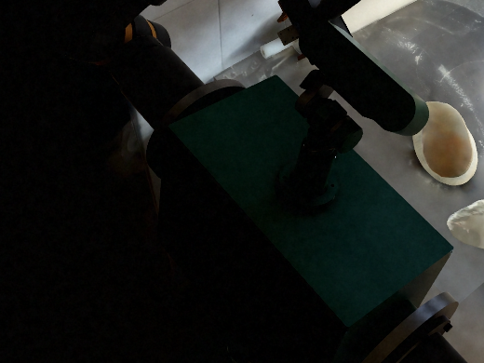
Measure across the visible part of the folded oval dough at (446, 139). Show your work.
Actual span: about 8.7 cm
Edges: (421, 139), (470, 139)
Span in the image = 470 - 421 = 49 px
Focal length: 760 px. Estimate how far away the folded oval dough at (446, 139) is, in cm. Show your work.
Distance from the camera = focal length * actual span / span in the image = 760 * 8.7 / 49 = 134.9 cm
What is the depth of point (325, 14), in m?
1.287
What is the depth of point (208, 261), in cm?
95.8
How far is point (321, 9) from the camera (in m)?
1.288
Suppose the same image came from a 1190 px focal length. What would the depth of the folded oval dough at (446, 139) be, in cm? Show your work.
Distance from the camera = focal length * actual span / span in the image = 1190 * 8.7 / 49 = 211.3 cm
